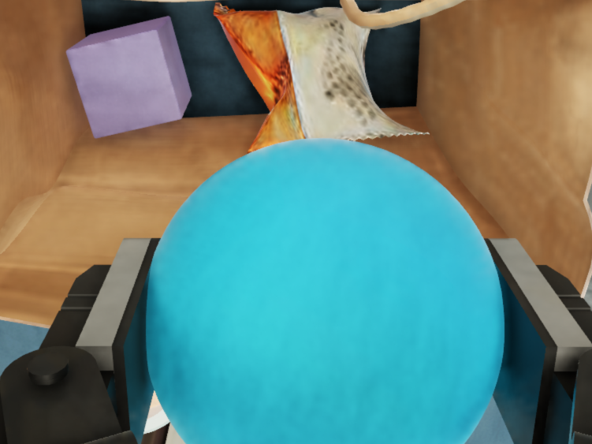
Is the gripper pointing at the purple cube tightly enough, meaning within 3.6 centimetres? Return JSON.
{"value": false}
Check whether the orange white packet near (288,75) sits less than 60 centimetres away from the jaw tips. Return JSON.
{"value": true}
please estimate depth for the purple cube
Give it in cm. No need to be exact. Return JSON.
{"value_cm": 38}
